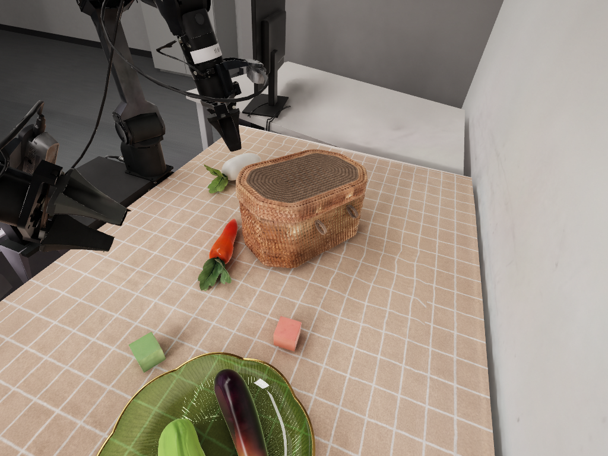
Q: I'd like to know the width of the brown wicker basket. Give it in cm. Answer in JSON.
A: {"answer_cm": 25.2}
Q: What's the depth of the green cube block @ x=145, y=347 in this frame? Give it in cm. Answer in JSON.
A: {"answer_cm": 46.2}
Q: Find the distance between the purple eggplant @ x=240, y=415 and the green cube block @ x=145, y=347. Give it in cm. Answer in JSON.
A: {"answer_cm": 17.7}
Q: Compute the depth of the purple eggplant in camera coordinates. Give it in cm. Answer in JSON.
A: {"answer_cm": 39.1}
